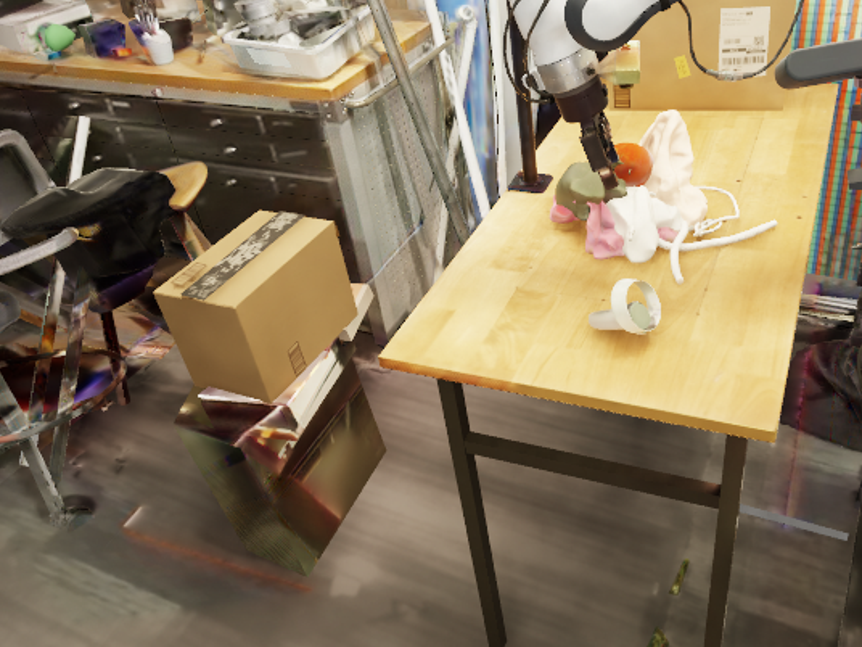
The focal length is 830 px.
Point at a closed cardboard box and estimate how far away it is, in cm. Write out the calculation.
Position in the image: (272, 290)
Endpoints: (186, 367), (340, 249)
Size in pixels = √((340 − 186)² + (367 − 249)²) = 194 px
Real size ≈ 41.3 cm
Depth = focal length × real size ÷ size in pixels = 830 × 41.3 ÷ 194 = 176.7 cm
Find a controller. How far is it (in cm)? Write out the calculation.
Position in the image: (632, 316)
Endpoints: (623, 328), (629, 278)
Size in pixels = √((629 − 623)² + (328 − 278)²) = 50 px
Real size ≈ 7.3 cm
Depth = focal length × real size ÷ size in pixels = 830 × 7.3 ÷ 50 = 121.2 cm
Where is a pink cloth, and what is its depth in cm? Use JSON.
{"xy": [599, 235], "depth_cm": 144.3}
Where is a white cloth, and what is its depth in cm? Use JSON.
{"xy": [645, 221], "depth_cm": 142.2}
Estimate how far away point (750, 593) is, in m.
1.875
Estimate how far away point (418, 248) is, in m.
2.604
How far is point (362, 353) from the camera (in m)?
2.746
